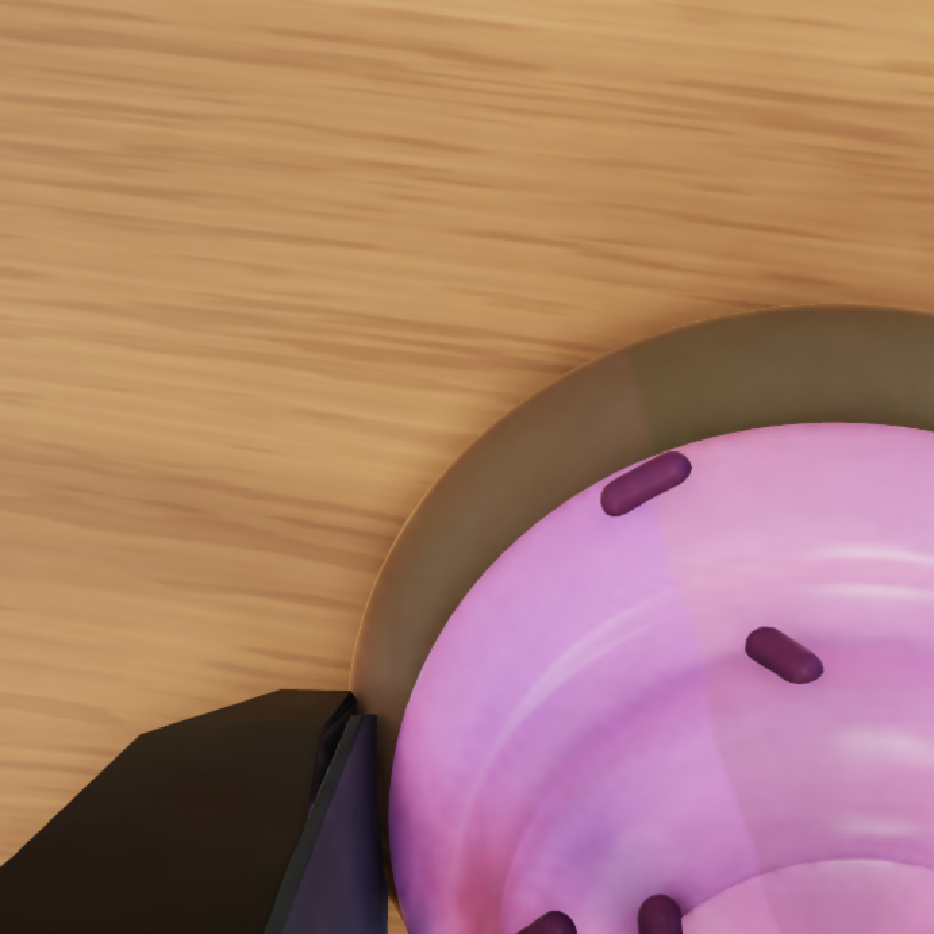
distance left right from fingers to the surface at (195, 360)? 4.1 cm left.
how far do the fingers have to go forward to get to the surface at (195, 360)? 2.6 cm.
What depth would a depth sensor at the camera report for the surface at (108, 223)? 10.6 cm.
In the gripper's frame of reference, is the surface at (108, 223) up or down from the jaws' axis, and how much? 2.7 cm up.
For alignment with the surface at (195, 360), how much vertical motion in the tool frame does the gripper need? 1.8 cm up.
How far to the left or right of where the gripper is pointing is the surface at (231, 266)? 3.8 cm left.
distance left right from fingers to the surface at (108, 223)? 4.5 cm left.
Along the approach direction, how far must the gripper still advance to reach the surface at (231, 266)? 2.6 cm.
